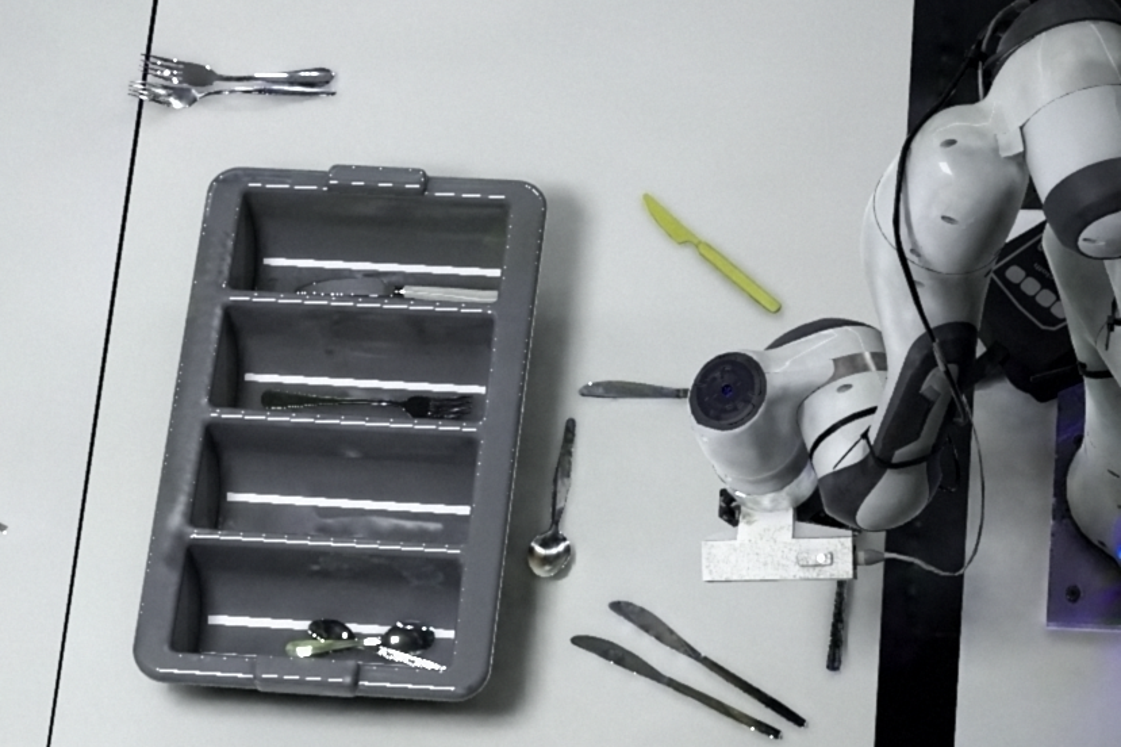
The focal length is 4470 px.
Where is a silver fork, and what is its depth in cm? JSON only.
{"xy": [417, 408], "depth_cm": 419.2}
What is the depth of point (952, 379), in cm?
354.4
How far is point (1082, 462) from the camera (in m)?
3.965
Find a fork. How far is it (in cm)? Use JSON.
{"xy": [179, 94], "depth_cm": 439.5}
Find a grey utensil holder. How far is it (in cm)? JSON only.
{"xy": [363, 536], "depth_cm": 414.1}
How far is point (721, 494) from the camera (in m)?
3.939
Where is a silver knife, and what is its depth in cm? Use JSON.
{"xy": [663, 629], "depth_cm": 406.7}
